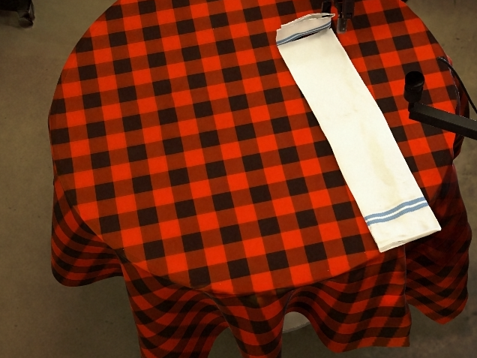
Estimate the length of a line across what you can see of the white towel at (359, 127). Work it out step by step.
Physical size ≈ 14.0 cm
Endpoints: (329, 143), (383, 116)
Size in pixels = √((383 - 329)² + (143 - 116)²) = 60 px
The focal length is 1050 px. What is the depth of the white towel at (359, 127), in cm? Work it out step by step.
Depth = focal length × physical size / size in pixels = 1050 × 14.0 / 60 = 245.0 cm
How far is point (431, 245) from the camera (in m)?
2.443
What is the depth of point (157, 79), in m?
2.417
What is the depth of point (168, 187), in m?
2.265
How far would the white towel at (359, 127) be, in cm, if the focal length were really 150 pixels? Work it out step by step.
Depth = focal length × physical size / size in pixels = 150 × 14.0 / 60 = 35.0 cm
